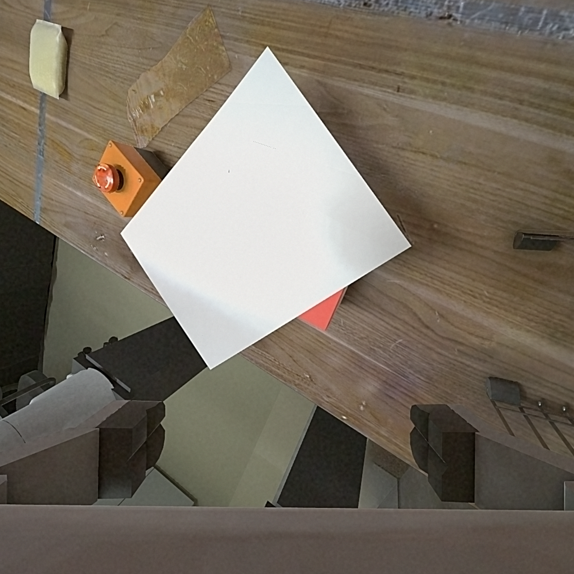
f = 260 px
**Question:** Between the white paper seen at (268,287) and the brownish clear adhesive wrap seen at (195,71), which is further from where the shot was taken?
A) the brownish clear adhesive wrap
B) the white paper
**Answer:** A

**Question:** Between the surface at (47,159) and the red lid seen at (318,314), which is further from where the shot was taken?
A) the surface at (47,159)
B) the red lid seen at (318,314)
**Answer:** A

**Question:** Between the wire file holder seen at (502,393) and the surface at (456,437), which is further from where the shot was taken?
A) the wire file holder seen at (502,393)
B) the surface at (456,437)
**Answer:** A

**Question:** Between the surface at (279,309) and the surface at (93,364), which is further from where the shot was taken?
A) the surface at (93,364)
B) the surface at (279,309)
**Answer:** A

